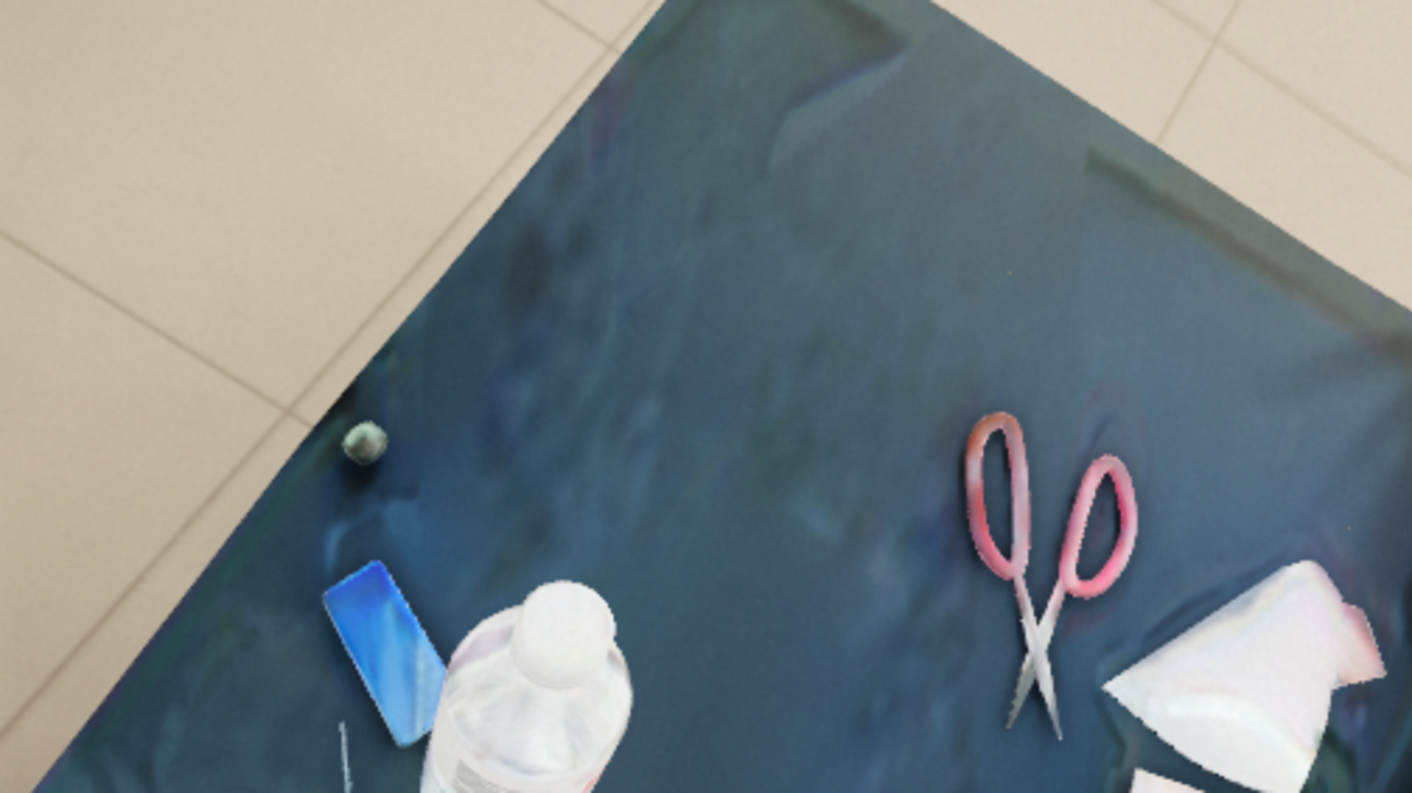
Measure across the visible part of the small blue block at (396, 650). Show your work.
Actual span ≈ 3.3 cm
Opposite edges: (358, 671), (425, 635)
Span in pixels = √((425 − 358)² + (671 − 635)²) = 76 px
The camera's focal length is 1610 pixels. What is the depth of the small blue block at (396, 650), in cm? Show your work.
Depth = focal length × actual span / span in pixels = 1610 × 3.3 / 76 = 69.9 cm
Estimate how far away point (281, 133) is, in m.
1.669
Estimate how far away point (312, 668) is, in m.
0.713
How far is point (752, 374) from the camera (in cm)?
84.7
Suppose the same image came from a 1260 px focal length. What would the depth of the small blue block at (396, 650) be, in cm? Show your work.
Depth = focal length × actual span / span in pixels = 1260 × 3.3 / 76 = 54.7 cm
